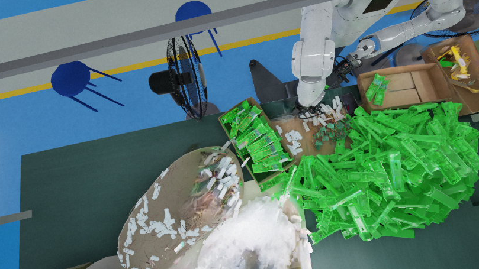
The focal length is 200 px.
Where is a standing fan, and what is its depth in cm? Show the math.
Location: (164, 82)
Opposite edges: (152, 92), (204, 72)
Apparent size = sqrt((204 - 152)**2 + (92 - 72)**2) = 56 px
True size ~ 27.8 cm
Depth = focal length * true size / apparent size = 200 * 27.8 / 56 = 99.3 cm
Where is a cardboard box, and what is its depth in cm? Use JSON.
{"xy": [414, 92], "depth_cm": 114.8}
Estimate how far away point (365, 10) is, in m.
0.737
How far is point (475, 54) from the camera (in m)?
1.100
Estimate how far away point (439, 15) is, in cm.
86.6
